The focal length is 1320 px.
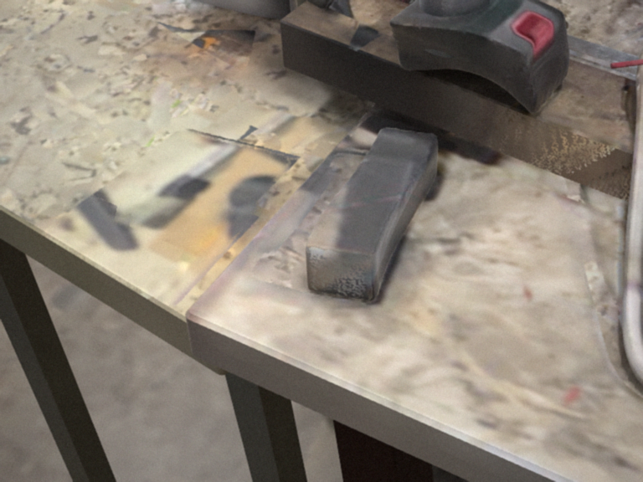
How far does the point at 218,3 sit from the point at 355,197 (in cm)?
30.0

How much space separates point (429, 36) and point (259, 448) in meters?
0.406

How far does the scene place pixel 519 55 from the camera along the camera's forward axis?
0.721m

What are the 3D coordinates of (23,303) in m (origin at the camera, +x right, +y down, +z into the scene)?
(-0.269, 0.056, 1.193)

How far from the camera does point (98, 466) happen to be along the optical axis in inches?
55.26

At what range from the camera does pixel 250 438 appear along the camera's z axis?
101.6 centimetres

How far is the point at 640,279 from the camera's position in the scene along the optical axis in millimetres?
678

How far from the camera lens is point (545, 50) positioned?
2.421ft

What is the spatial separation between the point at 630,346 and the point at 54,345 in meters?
0.729

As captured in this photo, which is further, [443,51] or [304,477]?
[304,477]

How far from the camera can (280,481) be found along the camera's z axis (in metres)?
1.041

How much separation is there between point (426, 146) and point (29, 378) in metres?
0.659

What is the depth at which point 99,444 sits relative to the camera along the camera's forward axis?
1390 mm

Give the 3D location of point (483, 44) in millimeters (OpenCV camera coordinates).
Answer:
(89, -108, 728)

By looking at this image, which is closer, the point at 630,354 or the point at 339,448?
the point at 630,354

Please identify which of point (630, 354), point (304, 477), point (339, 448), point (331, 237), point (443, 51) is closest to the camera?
point (630, 354)

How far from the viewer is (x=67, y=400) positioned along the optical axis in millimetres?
1309

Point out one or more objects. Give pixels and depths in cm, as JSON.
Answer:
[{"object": "dark grey block", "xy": [372, 238], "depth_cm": 69.6}]
